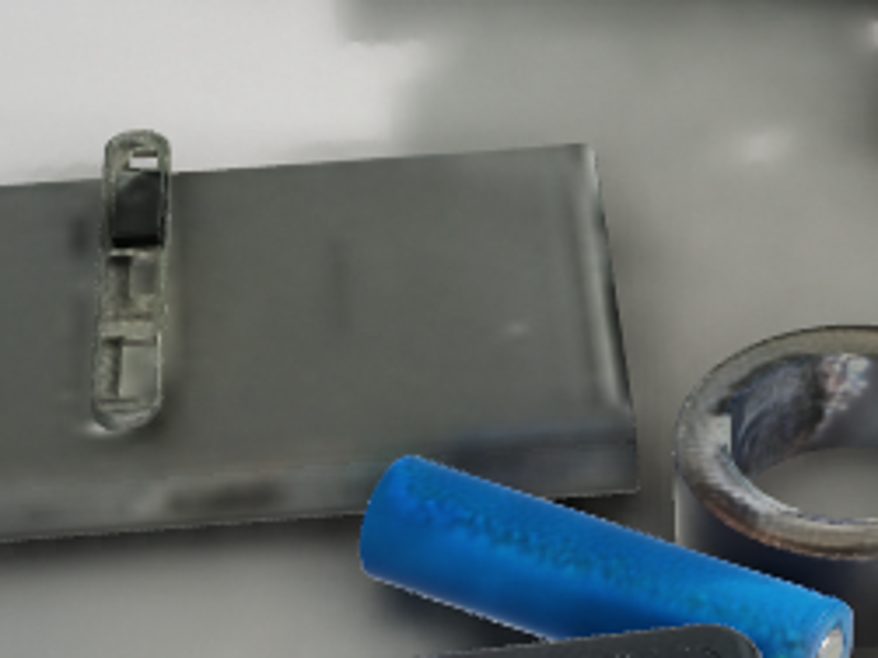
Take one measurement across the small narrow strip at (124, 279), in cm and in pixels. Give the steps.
Actual size: about 1.1 cm
Opposite edges: (98, 278), (167, 281)
Size in pixels = sqrt((167 - 98)^2 + (281 - 278)^2) = 69 px
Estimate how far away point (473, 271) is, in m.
0.786
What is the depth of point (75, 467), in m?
0.752
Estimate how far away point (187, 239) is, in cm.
79.3
